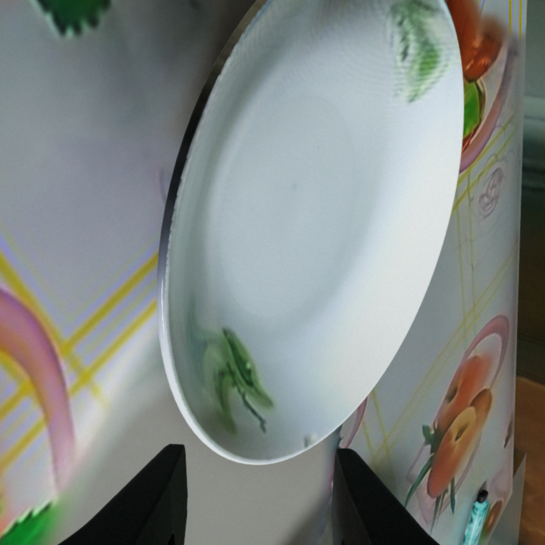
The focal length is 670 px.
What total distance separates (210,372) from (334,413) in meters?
0.074

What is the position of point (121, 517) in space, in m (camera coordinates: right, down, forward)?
(-0.019, 0.030, 0.082)

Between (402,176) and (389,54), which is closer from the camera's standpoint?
(389,54)

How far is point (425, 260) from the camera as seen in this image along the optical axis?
0.918 ft

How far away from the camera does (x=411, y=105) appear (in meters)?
0.250

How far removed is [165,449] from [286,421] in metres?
0.126

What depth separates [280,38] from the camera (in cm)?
18.0

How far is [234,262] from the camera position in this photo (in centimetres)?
21.0

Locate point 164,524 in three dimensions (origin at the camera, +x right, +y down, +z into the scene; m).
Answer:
(-0.015, 0.035, 0.092)

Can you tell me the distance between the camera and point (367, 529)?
0.081 m

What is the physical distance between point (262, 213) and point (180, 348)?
0.204 ft

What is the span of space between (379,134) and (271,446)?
0.393ft

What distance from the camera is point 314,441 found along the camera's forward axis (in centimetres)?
23.9

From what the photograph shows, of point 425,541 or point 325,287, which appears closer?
point 425,541

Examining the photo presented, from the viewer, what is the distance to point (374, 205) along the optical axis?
0.866ft

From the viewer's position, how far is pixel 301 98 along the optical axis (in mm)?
213
